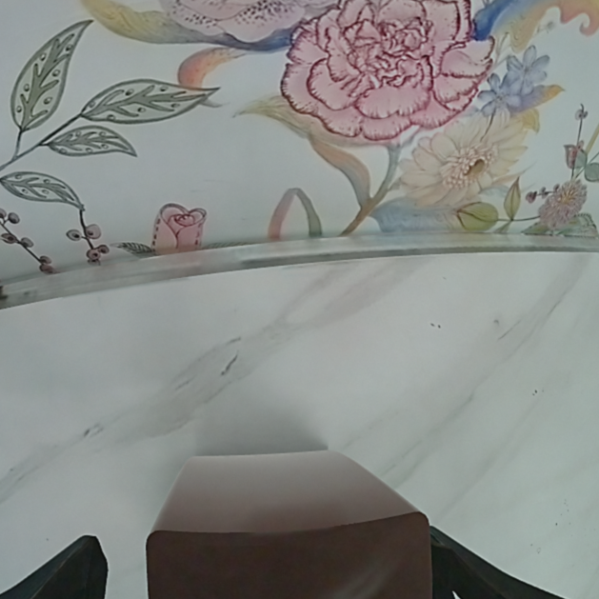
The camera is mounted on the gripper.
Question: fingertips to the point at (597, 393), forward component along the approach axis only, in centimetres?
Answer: About 14.0 cm

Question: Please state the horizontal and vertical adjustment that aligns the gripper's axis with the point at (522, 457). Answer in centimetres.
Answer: 21.5 cm right, 7.4 cm down

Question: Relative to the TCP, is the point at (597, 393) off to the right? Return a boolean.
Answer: True

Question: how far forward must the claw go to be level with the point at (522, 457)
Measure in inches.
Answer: About 4.5 in

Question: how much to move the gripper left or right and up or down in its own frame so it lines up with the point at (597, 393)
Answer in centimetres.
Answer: 34.2 cm right, 4.2 cm down

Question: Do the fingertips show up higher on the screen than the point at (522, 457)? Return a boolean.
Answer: False

